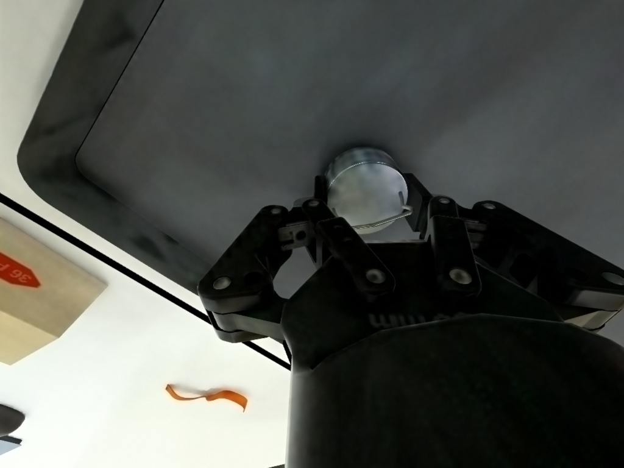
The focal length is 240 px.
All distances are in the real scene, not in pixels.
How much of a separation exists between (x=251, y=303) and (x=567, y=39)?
19.8 centimetres

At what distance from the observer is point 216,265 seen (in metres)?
0.084

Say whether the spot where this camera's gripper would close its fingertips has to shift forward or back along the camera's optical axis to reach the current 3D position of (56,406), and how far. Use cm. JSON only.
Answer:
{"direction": "forward", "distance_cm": 25.5}

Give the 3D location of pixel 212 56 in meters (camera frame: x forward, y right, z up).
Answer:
(0.128, -0.053, 0.095)

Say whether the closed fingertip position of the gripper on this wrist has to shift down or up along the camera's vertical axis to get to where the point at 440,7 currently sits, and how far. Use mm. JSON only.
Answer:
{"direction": "up", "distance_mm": 77}

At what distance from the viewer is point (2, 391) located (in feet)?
1.273

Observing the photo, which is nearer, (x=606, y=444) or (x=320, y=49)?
(x=606, y=444)

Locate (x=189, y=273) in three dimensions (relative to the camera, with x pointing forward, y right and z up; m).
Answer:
(0.197, -0.101, -0.033)

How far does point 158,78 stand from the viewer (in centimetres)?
13.4

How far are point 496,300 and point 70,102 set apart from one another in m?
0.213

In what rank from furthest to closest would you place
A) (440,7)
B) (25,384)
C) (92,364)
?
(25,384) → (92,364) → (440,7)

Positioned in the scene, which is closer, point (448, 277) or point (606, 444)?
point (606, 444)

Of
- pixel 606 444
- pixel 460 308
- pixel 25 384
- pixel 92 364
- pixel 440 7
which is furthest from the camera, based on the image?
pixel 25 384

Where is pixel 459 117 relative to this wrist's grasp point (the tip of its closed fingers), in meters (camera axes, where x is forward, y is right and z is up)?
(-0.021, 0.055, 0.037)

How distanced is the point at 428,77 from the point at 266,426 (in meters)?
0.581

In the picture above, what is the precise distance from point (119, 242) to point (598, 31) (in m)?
0.304

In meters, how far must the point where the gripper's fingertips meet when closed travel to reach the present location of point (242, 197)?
0.085

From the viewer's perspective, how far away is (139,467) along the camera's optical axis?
636 millimetres

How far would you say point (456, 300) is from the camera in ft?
0.230

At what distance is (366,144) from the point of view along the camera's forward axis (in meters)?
0.153

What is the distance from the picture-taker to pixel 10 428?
1.374 ft

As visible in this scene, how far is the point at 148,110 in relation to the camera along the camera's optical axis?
0.470ft

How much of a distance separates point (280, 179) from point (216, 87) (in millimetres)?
64

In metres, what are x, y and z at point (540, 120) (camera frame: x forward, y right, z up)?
(0.144, 0.137, 0.068)

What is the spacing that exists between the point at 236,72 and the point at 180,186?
8.5 centimetres

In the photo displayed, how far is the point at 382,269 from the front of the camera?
0.075 meters

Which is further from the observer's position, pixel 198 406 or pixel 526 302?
pixel 198 406
